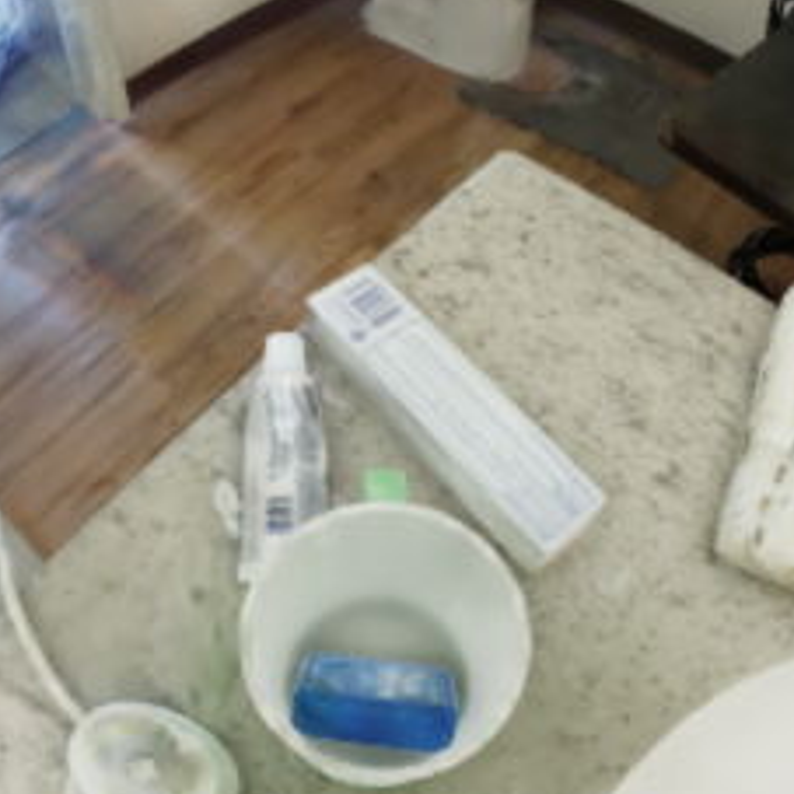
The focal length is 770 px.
Q: Is the breadth of the white toothpaste box at <536, 470> smaller than 7 cm? Yes or no?
A: Yes.
